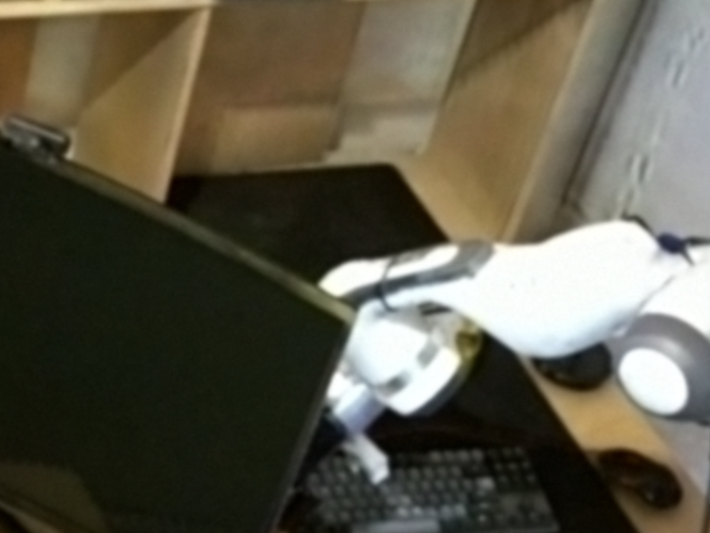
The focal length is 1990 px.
Tell me how far into the scene the black curved monitor @ (175, 353) sits, measured from the camera. (in m)
approximately 1.98 m
Which is nearer to us in this shot, the spot at pixel (571, 132) or the spot at pixel (323, 40)?
the spot at pixel (323, 40)
What's the camera depth reading for the spot at pixel (34, 25), in m?
approximately 2.56 m
Please compare the spot at pixel (696, 330) and the black computer mouse @ (650, 482) and say which is nearer to the camera.
the spot at pixel (696, 330)
Say the depth of the spot at pixel (429, 432). (in m)
approximately 2.59 m
How far away does the spot at pixel (232, 316) sit from the point where this was shot, in m?
approximately 1.94 m
Taking depth into account, what's the distance between the spot at pixel (232, 316) and the black curved monitor @ (175, 353), in m?
approximately 0.08 m
How far are the spot at pixel (571, 132) and the black computer mouse @ (650, 482) from each other, in m?
approximately 0.86 m
